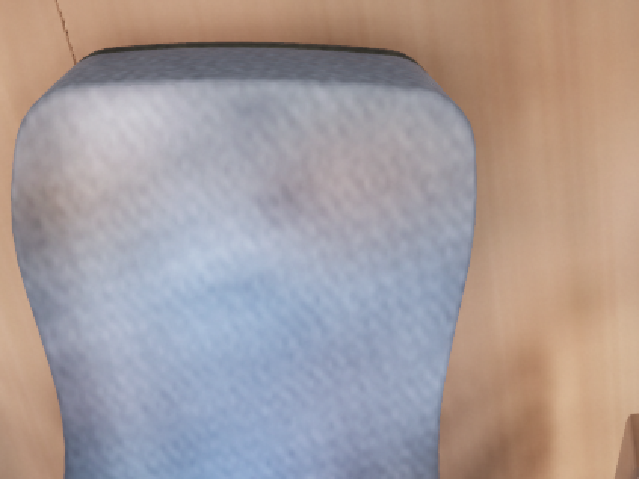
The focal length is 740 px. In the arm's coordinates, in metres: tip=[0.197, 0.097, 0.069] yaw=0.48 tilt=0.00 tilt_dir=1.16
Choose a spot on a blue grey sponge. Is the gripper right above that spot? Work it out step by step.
Blue grey sponge: pixel (243, 233)
Spot straight below the gripper: (252, 414)
Gap right in the picture ≈ -0.002 m
Gap up in the picture ≈ 0.035 m
Picture right, in the arm's axes = (cos(yaw), sin(yaw)) = (cos(0.48), sin(0.48)) = (0.887, 0.462)
Picture up, in the arm's axes = (-sin(yaw), cos(yaw)) = (-0.462, 0.887)
Move = gap right * picture right + gap up * picture up = -0.002 * (0.887, 0.462) + 0.035 * (-0.462, 0.887) = (-0.018, 0.030) m
New position = tip + move = (0.197, 0.097) + (-0.018, 0.030) = (0.179, 0.127) m
Length of the move = sqrt((-0.018)^2 + 0.030^2) = 0.035 m
Lined up (within 0.02 m)? 0.035 >= 0.02, so no
